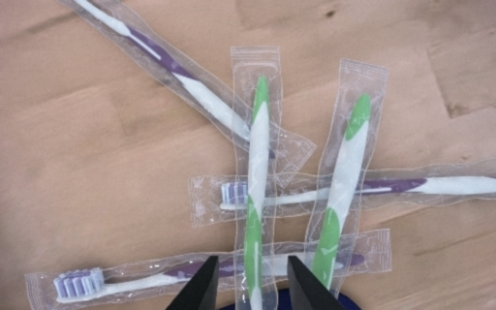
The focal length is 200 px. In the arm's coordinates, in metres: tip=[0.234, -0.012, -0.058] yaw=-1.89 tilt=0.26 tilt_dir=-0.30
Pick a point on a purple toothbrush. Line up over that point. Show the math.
Purple toothbrush: pixel (178, 69)
Spot straight below the gripper: (252, 255)
Gap right in the image ≈ -0.041 m
Gap up in the image ≈ 0.098 m
Image right, in the arm's axes = (cos(yaw), sin(yaw)) = (cos(-1.89), sin(-1.89)) = (-0.314, -0.949)
Image up, in the arm's axes = (-sin(yaw), cos(yaw)) = (0.949, -0.314)
Move = gap right × image right + gap up × image up = -0.041 × (-0.314, -0.949) + 0.098 × (0.949, -0.314) = (0.106, 0.008) m
Goal = tip + move = (0.234, -0.012) + (0.106, 0.008) = (0.340, -0.004) m
Distance to move = √(0.106² + 0.008²) = 0.106 m
Lined up already (within 0.02 m)? 0.106 ≥ 0.02, so no
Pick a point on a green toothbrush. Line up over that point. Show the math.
Green toothbrush: pixel (257, 159)
Spot straight below the gripper: (252, 255)
Gap right in the image ≈ 0.002 m
Gap up in the image ≈ 0.048 m
Image right, in the arm's axes = (cos(yaw), sin(yaw)) = (cos(-1.89), sin(-1.89)) = (-0.314, -0.949)
Image up, in the arm's axes = (-sin(yaw), cos(yaw)) = (0.949, -0.314)
Move = gap right × image right + gap up × image up = 0.002 × (-0.314, -0.949) + 0.048 × (0.949, -0.314) = (0.045, -0.017) m
Goal = tip + move = (0.234, -0.012) + (0.045, -0.017) = (0.279, -0.029) m
Distance to move = √(0.045² + (-0.017)²) = 0.048 m
Lined up already (within 0.02 m)? 0.048 ≥ 0.02, so no
